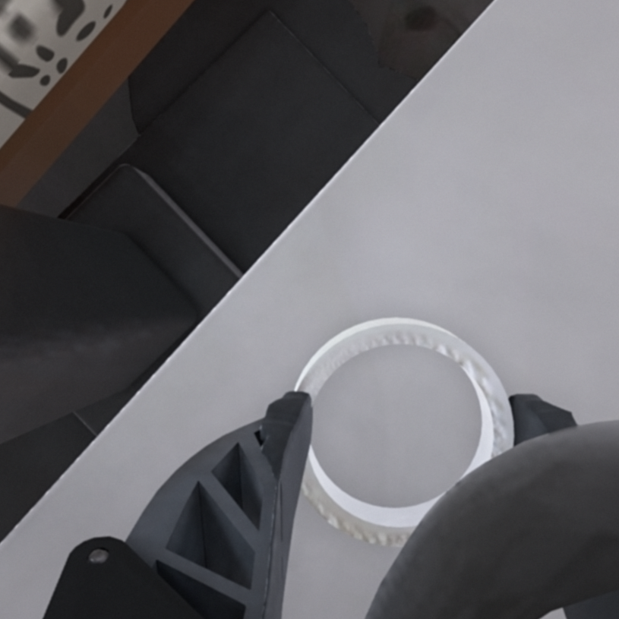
[request] Report the depth value at the clear tape roll located at (x=497, y=431).
[reply] Estimated at 159 mm.
[request] whether the point at (x=203, y=135) is farther from the viewer than the point at (x=120, y=558)
Yes or no?
[reply] Yes.
[request] I want to know how far the point at (x=262, y=129) is from the camera.
[reply] 883 mm or so.
[request] Which lies at a shorter distance from the camera: the point at (x=52, y=351) or the point at (x=5, y=328)?
[reply] The point at (x=5, y=328), I think.
